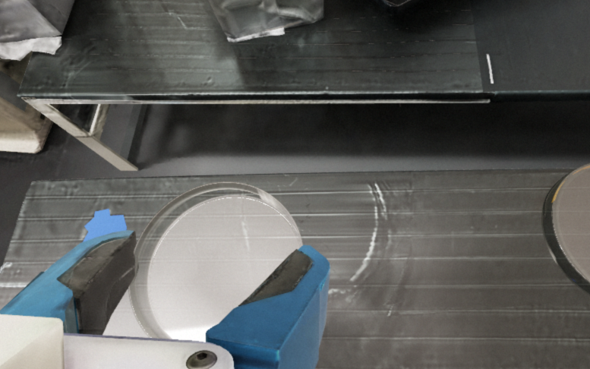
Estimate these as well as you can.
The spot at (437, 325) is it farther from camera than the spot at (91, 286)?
yes
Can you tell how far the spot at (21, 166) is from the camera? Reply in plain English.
The depth is 0.490 m.
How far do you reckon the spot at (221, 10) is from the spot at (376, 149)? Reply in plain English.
The distance is about 0.230 m.
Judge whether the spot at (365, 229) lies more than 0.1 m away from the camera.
yes
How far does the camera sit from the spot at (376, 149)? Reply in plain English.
Around 0.435 m.
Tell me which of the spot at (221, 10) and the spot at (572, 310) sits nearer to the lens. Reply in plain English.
Pretty sure it's the spot at (572, 310).
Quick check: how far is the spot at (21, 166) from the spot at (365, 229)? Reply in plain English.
Just about 0.461 m.
